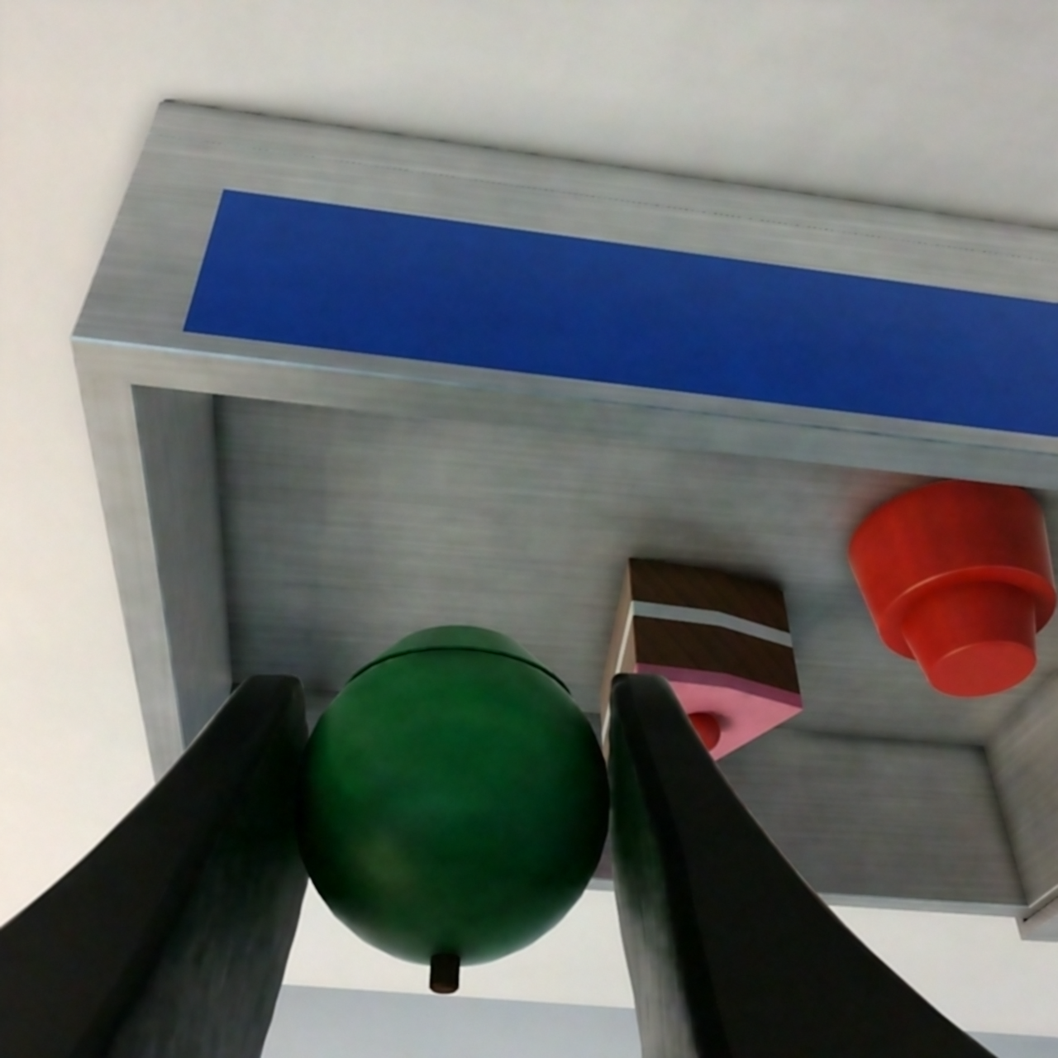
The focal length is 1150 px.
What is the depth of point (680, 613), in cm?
20.4
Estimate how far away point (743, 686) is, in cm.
19.8
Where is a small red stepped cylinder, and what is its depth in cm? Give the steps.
Position in the image: (919, 589)
Opposite edges: (937, 482), (971, 696)
Apparent size = √((971 - 937)² + (696 - 482)²) = 217 px
True size ≈ 3.7 cm
Depth = focal length × true size / apparent size = 1150 × 3.7 / 217 = 19.6 cm
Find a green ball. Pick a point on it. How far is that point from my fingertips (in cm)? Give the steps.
Where the fingertips would meet: at (457, 747), depth ≈ 13.3 cm
Green ball: at (499, 788), depth ≈ 10.9 cm
Ahead = object depth - fingertip depth = 10.9 - 13.3 = -2.4 cm
Right of the fingertips ≈ 0.5 cm
Down from the fingertips ≈ -0.1 cm
Distance = √(ahead² + right² + down²) = √((-2.4)² + 0.5² + (-0.1)²) = 2.5 cm
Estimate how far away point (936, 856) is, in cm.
24.5
